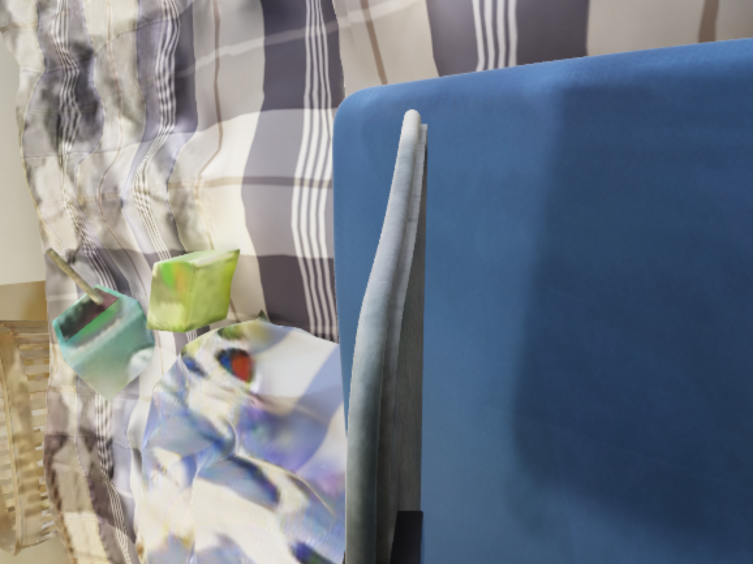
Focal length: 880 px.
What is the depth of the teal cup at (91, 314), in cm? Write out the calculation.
Actual span ≈ 10.7 cm
Edges: (60, 348), (113, 290)
Span in pixels = sqrt((113 - 60)^2 + (348 - 290)^2) = 79 px
Distance = focal length * actual span / span in pixels = 880 * 10.7 / 79 = 119.2 cm
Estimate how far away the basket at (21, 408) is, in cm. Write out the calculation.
Actual span ≈ 56.8 cm
Edges: (4, 320), (14, 556)
Span in pixels = sqrt((14 - 4)^2 + (556 - 320)^2) = 236 px
Distance = focal length * actual span / span in pixels = 880 * 56.8 / 236 = 211.8 cm
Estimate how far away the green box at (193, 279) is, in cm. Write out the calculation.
Actual span ≈ 9.2 cm
Edges: (188, 331), (197, 251)
Span in pixels = sqrt((197 - 188)^2 + (331 - 251)^2) = 81 px
Distance = focal length * actual span / span in pixels = 880 * 9.2 / 81 = 100.0 cm
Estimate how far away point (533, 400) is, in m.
0.44
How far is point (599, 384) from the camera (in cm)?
40.6
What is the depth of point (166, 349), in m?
1.24
